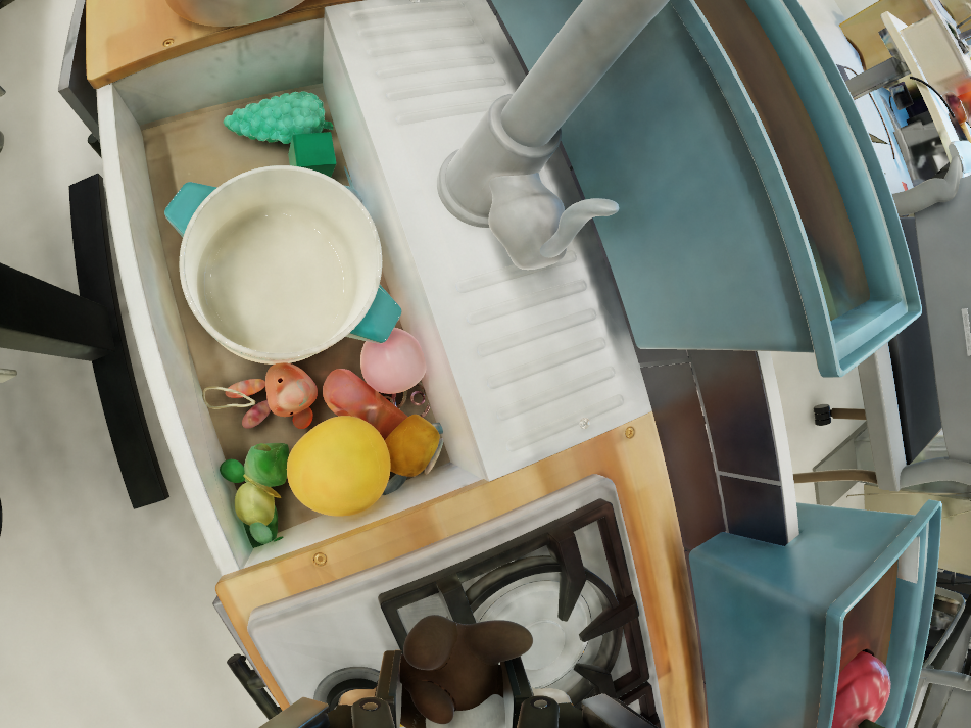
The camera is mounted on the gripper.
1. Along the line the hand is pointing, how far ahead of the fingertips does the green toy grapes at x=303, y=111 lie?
11.5 centimeters
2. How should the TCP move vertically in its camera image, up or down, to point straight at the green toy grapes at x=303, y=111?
up
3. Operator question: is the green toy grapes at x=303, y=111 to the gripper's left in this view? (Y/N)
Y
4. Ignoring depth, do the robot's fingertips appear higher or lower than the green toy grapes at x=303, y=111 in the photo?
lower
